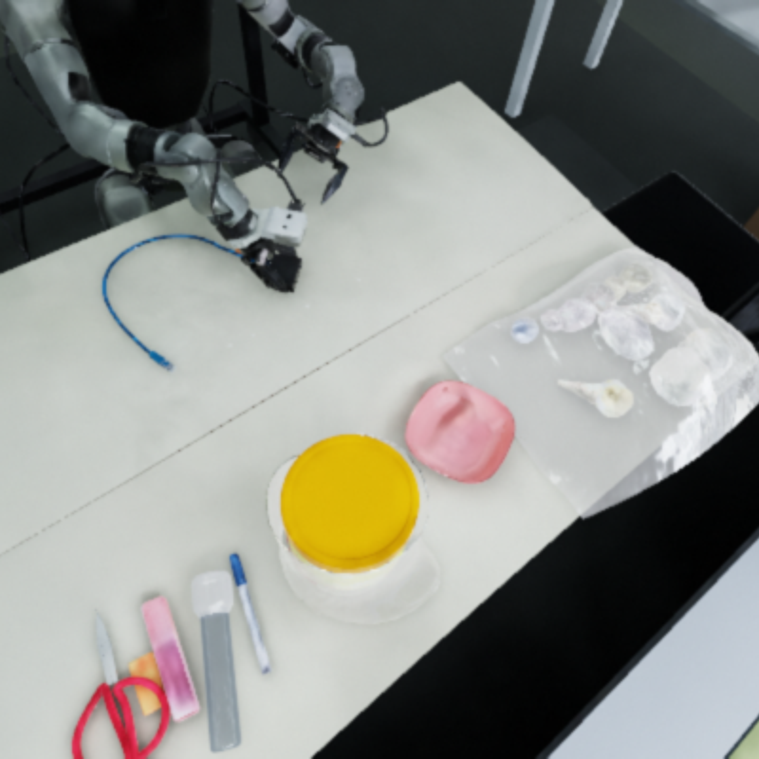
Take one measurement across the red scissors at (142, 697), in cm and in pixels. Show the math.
True size ≈ 8.1 cm
Opposite edges: (96, 688), (168, 702)
Apparent size = sqrt((168 - 96)^2 + (702 - 688)^2) = 73 px
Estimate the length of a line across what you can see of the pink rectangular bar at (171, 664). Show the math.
True size ≈ 13.5 cm
Opposite edges: (153, 599), (187, 718)
Apparent size = sqrt((187 - 153)^2 + (718 - 599)^2) = 124 px
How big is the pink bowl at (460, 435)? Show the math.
True size ≈ 14.3 cm
Opposite edges: (413, 408), (506, 454)
Apparent size = sqrt((506 - 413)^2 + (454 - 408)^2) = 104 px
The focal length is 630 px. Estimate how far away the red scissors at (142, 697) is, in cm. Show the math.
Depth = focal length * true size / apparent size = 630 * 8.1 / 73 = 69.9 cm
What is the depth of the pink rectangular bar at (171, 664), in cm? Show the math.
Depth = focal length * true size / apparent size = 630 * 13.5 / 124 = 68.6 cm
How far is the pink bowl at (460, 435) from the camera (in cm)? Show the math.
Depth = focal length * true size / apparent size = 630 * 14.3 / 104 = 86.6 cm
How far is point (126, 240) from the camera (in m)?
0.99
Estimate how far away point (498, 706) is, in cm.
142.5
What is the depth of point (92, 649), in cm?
71.6
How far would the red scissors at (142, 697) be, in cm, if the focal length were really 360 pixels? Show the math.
Depth = focal length * true size / apparent size = 360 * 8.1 / 73 = 39.9 cm
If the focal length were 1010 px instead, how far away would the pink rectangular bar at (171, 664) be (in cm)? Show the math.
Depth = focal length * true size / apparent size = 1010 * 13.5 / 124 = 110.0 cm
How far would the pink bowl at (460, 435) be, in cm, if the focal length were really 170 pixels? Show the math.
Depth = focal length * true size / apparent size = 170 * 14.3 / 104 = 23.4 cm
